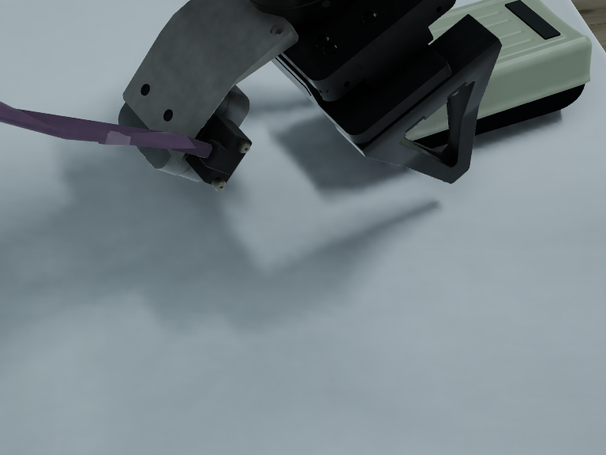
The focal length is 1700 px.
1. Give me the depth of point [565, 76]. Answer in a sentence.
The estimated depth of point [565, 76] from the camera is 74.7 cm.
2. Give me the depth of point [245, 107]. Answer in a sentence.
The estimated depth of point [245, 107] from the camera is 67.2 cm.
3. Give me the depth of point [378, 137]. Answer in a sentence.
The estimated depth of point [378, 137] from the camera is 63.9 cm.
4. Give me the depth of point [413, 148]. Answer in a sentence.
The estimated depth of point [413, 148] from the camera is 67.2 cm.
